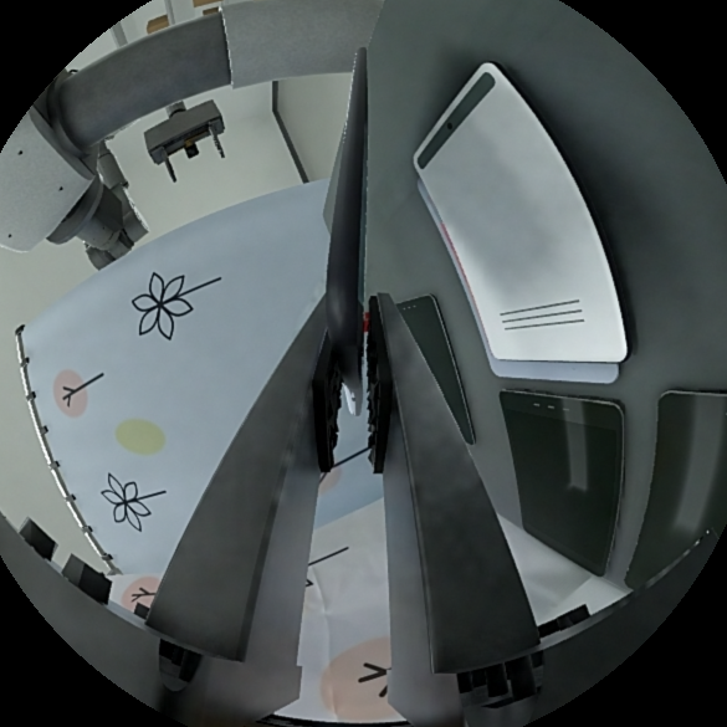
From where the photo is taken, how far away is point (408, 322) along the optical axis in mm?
386

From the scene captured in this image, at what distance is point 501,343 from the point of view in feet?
0.699

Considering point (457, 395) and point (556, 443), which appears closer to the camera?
point (556, 443)

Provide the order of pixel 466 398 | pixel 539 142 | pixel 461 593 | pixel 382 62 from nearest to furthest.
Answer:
1. pixel 461 593
2. pixel 539 142
3. pixel 382 62
4. pixel 466 398

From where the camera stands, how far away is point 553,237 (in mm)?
127

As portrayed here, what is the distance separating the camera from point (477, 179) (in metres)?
0.156

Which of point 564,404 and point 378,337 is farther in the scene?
point 564,404

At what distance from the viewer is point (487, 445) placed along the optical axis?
31.5cm

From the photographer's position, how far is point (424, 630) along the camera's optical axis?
0.045 ft

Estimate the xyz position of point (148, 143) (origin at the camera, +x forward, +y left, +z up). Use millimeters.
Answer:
(313, 422, 431)

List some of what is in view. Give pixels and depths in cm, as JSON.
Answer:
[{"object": "black tablet", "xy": [559, 466], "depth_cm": 19.4}]

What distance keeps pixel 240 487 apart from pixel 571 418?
226mm

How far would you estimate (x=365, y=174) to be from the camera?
0.046m

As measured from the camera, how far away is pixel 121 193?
43.2 centimetres

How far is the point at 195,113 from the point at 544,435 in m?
0.766

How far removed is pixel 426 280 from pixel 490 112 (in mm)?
204

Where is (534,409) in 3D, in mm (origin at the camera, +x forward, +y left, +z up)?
(209, -147, -40)

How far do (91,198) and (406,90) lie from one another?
0.577 metres
